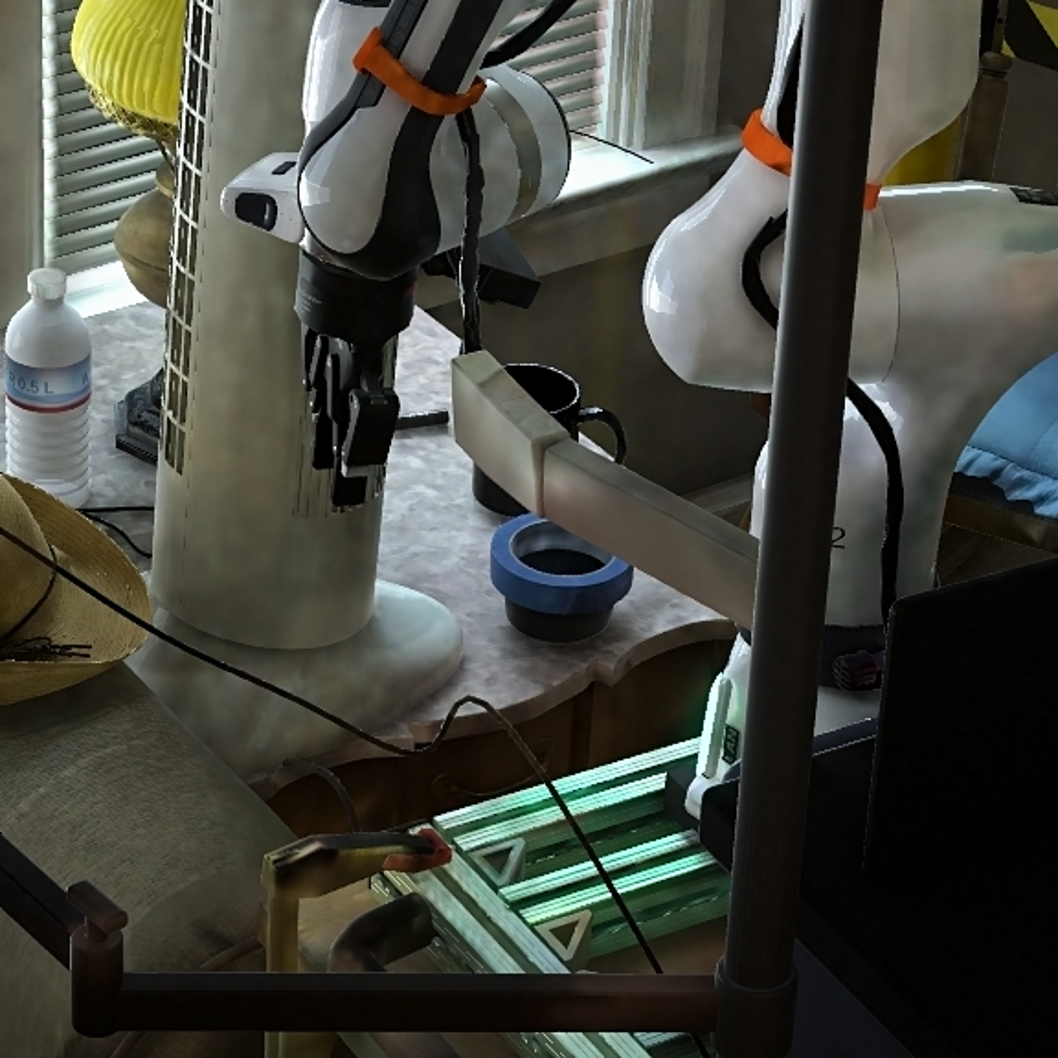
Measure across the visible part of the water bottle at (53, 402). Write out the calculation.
Physical size ~ 6.4 cm
Edges: (5, 402), (91, 402)
Apparent size = 91 - 5 = 86 px
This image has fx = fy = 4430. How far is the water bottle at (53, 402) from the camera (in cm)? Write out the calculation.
Distance from the camera = focal length * physical size / apparent size = 4430 * 6.4 / 86 = 329.7 cm
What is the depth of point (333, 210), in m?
2.597
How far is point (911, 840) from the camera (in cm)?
226.9
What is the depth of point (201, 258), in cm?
299.2
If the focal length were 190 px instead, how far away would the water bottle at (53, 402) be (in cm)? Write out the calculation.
Distance from the camera = focal length * physical size / apparent size = 190 * 6.4 / 86 = 14.1 cm
